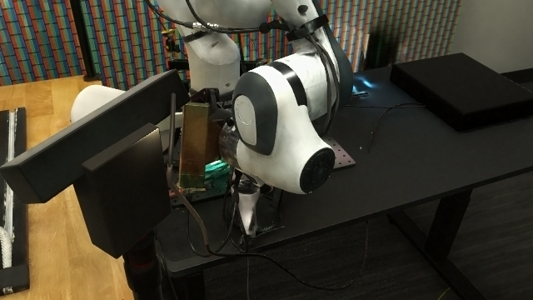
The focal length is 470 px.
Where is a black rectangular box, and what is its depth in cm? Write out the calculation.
Position in the image: (446, 78)
Edges: (406, 61), (510, 120)
Apparent size = √((510 − 406)² + (120 − 61)²) = 120 px
Physical size ≈ 35.3 cm
Distance = focal length × physical size / apparent size = 470 × 35.3 / 120 = 138.3 cm
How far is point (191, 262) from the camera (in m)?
0.906
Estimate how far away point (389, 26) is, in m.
2.173
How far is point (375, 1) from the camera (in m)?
2.072
